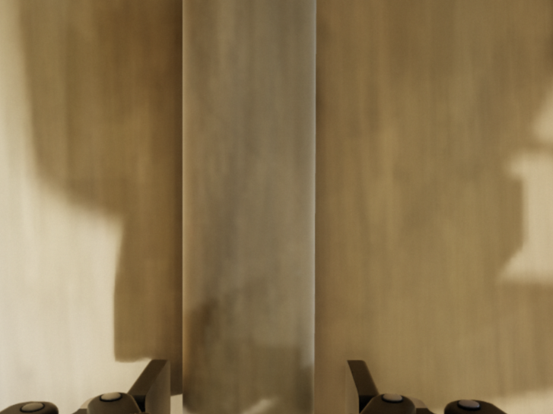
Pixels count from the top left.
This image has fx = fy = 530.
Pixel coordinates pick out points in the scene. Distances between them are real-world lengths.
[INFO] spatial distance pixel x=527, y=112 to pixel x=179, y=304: 163 millimetres
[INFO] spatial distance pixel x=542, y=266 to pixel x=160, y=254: 160 millimetres
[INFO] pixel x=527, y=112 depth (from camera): 224 millimetres
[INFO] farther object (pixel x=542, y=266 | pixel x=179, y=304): pixel x=542, y=266
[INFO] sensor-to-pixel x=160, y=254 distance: 192 millimetres
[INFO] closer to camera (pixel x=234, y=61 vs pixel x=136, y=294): pixel x=234, y=61
